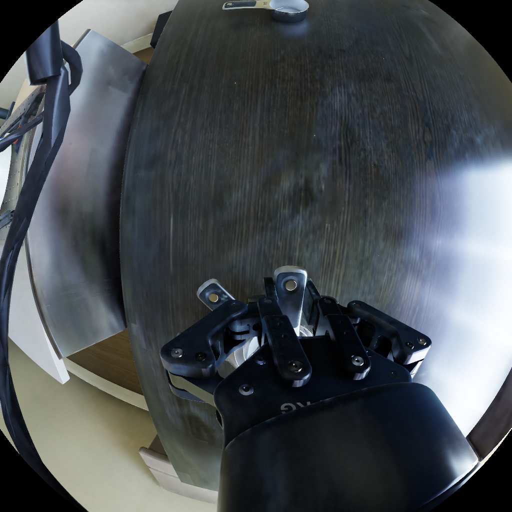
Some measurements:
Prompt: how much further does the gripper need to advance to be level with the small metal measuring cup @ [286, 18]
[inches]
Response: 4.1

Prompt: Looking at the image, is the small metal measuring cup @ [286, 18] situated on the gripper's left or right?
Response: right

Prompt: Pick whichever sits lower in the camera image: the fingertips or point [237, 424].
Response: point [237, 424]

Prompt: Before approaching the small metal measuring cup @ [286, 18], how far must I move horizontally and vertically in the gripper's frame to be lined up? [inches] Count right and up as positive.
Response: 0.8, 14.0

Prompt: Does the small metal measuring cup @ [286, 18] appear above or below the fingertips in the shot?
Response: above

